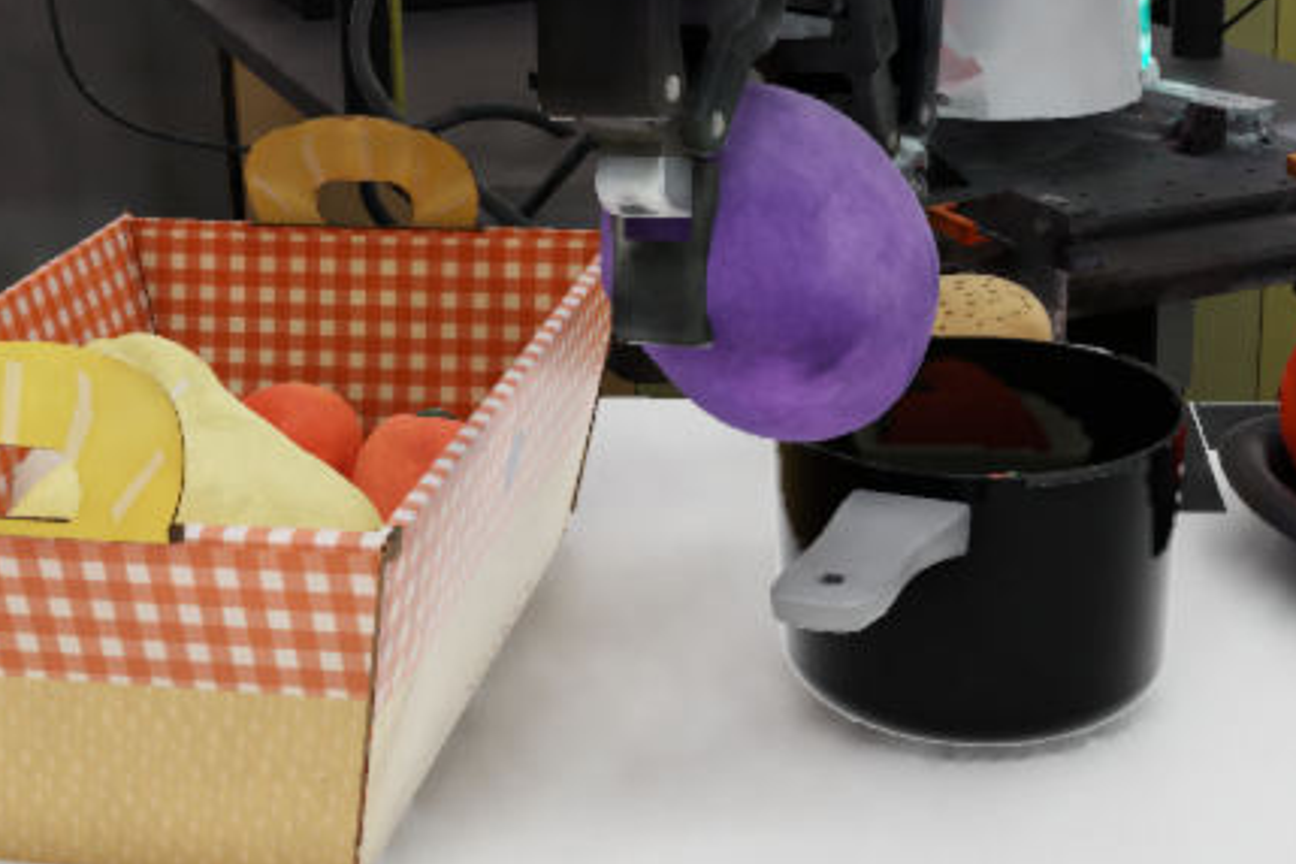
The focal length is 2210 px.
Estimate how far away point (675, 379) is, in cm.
47.0
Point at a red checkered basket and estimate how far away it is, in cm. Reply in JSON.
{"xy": [191, 654], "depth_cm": 50.3}
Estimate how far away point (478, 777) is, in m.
0.582
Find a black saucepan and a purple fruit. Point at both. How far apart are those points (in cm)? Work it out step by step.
Black saucepan: at (862, 593), depth ≈ 50.5 cm
Purple fruit: at (793, 264), depth ≈ 44.3 cm
Gap in the image plane ≈ 7.8 cm
Depth gap = 50.5 - 44.3 = 6.2 cm
Total distance = √(gap in the image plane² + depth gap²) = √(7.8² + 6.2²) = 10.0 cm
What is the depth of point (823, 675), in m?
0.598
